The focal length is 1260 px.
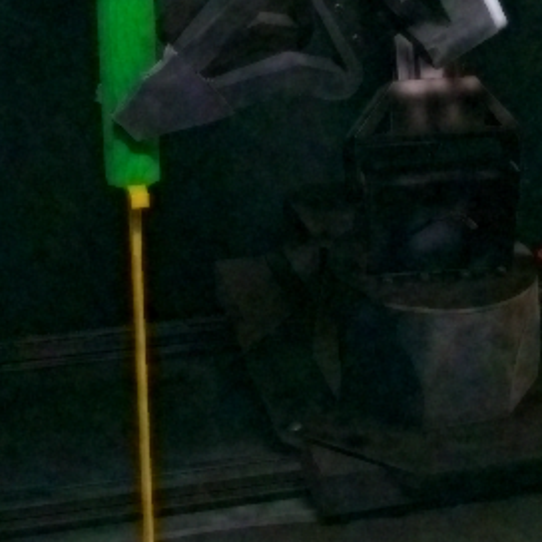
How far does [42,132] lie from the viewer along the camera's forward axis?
0.817 m

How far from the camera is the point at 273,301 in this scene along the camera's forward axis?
86.3cm

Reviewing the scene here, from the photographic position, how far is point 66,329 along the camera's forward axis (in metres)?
0.917

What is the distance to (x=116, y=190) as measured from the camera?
0.868 metres

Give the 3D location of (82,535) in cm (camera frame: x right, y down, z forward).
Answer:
(-10.3, 14.3, 70.7)

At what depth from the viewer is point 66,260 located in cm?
88.9

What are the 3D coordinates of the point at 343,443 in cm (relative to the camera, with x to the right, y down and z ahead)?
(4.0, 9.4, 70.8)

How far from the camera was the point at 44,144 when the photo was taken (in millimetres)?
823

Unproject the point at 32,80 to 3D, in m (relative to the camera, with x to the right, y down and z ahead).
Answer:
(-0.152, -0.121, 0.794)

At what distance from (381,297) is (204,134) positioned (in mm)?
234

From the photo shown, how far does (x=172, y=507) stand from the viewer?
0.719 meters

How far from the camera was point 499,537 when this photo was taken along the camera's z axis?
27.86 inches

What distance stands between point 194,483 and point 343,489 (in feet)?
0.279

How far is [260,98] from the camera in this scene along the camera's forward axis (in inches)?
16.04
